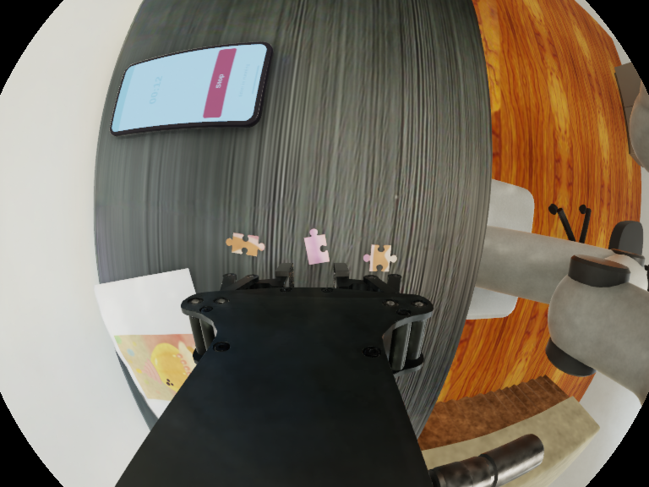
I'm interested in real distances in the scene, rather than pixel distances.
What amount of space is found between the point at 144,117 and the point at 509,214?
89.9cm

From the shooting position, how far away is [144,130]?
0.158 m

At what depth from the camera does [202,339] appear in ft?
0.260

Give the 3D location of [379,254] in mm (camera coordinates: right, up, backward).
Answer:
(42, -8, -184)

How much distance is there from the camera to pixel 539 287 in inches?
16.02

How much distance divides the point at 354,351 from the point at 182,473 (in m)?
0.045

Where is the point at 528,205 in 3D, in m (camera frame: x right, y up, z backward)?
(0.698, 0.131, -0.631)

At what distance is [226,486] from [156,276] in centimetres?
21.9

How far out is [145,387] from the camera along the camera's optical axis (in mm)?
212

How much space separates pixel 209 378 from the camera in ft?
0.136

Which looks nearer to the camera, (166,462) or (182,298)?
(166,462)

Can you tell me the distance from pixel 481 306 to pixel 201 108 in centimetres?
87.5

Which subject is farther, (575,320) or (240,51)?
(575,320)

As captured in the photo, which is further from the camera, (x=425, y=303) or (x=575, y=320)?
(x=575, y=320)

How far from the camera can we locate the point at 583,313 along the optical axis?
165 mm

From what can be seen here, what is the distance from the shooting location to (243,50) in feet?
0.485

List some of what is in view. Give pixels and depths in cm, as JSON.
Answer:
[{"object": "phone", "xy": [174, 92], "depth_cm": 15.2}]

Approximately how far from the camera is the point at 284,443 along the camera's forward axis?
0.028 metres
